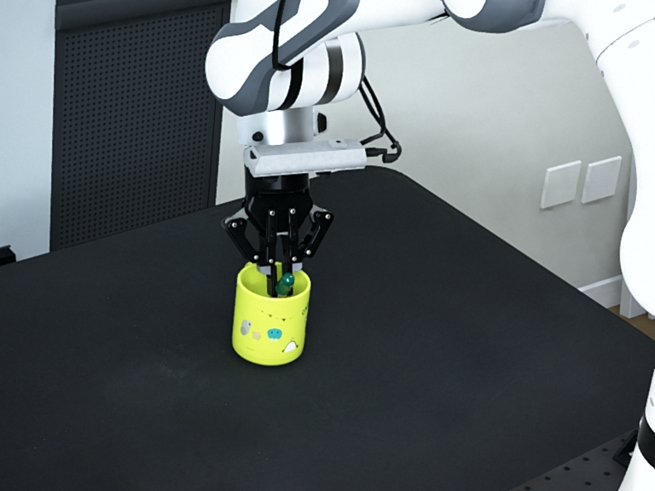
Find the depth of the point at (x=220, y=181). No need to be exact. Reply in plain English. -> As far as I can tell, the point at (x=220, y=181) is 3.0 metres from the camera.
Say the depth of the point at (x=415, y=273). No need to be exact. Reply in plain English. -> Looking through the camera, the point at (x=415, y=273) is about 2.4 metres away.
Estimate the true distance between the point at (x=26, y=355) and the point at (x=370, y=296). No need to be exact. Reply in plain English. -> The distance from the point at (x=26, y=355) to the point at (x=370, y=296) is 0.5 metres.
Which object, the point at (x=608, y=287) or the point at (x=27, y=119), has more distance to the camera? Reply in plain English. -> Checking the point at (x=608, y=287) against the point at (x=27, y=119), the farther from the camera turns out to be the point at (x=608, y=287).
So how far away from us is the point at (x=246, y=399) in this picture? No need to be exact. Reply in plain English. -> From the lens, the point at (x=246, y=399) is about 2.1 metres away.
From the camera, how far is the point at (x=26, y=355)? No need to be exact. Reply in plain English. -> From the viewpoint of this photo, the point at (x=26, y=355) is 2.1 metres away.
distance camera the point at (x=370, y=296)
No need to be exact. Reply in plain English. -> As far as I can tell, the point at (x=370, y=296) is 2.3 metres from the camera.
